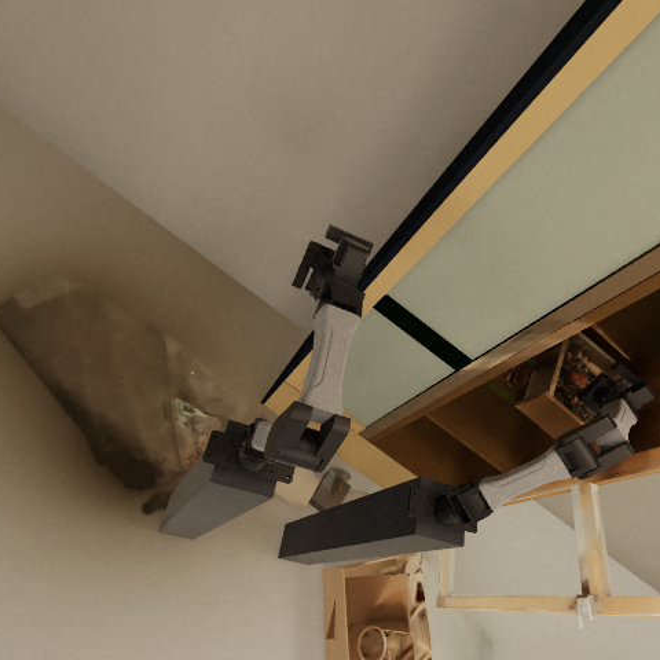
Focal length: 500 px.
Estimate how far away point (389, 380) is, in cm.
175.2
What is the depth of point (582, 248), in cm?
106.5
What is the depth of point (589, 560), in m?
1.403
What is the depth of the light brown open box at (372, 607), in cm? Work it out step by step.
True size ~ 43.2 cm
Endpoints: (323, 609), (425, 606)
Apparent size = sqrt((425 - 323)**2 + (609 - 606)**2) = 102 px
Distance from the camera = focal length * true size / apparent size = 500 * 43.2 / 102 = 211.8 cm
